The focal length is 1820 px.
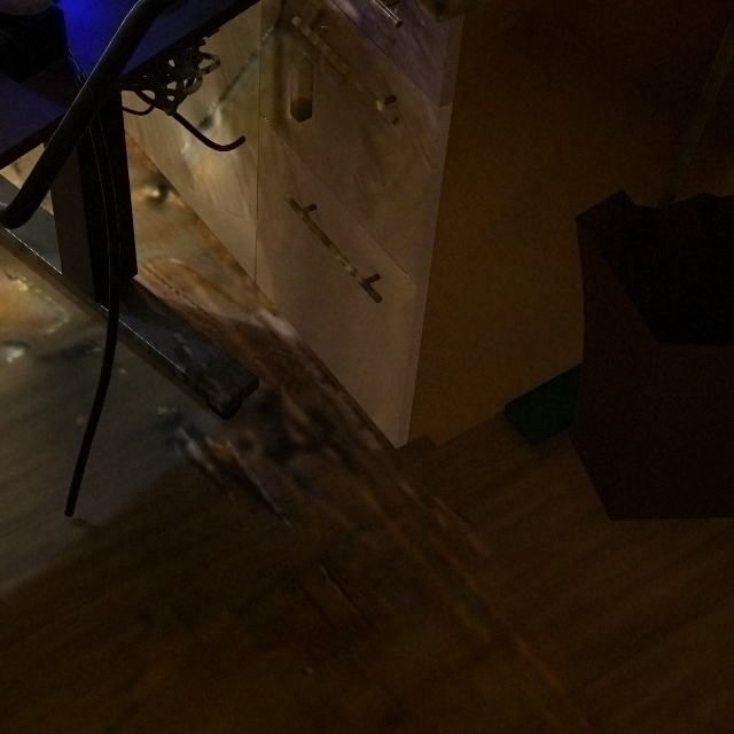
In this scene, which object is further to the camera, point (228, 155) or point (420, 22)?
point (228, 155)

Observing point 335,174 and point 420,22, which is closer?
point 420,22

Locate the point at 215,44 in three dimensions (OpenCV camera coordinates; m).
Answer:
(-0.200, -0.425, 2.395)

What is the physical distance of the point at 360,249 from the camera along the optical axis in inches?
90.02

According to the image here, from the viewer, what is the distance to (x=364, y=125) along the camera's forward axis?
7.012 ft

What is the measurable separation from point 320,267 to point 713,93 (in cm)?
55.9

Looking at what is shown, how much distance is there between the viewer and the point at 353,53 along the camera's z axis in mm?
2084

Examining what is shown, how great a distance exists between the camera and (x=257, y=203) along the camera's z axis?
250.3 centimetres

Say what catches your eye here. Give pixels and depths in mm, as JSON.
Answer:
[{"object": "cabinet drawer", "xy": [361, 323], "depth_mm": 2378}]

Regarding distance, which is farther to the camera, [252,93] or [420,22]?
[252,93]

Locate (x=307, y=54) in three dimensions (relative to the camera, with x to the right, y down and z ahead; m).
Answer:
(-0.071, -0.375, 2.182)

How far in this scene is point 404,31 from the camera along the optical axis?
1.967 m

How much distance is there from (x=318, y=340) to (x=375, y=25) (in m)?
0.616

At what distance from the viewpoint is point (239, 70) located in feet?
7.764

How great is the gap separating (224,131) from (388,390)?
1.407 feet

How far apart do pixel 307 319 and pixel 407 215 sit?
0.419 metres

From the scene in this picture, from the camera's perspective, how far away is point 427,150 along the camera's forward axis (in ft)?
6.678

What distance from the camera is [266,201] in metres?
2.470
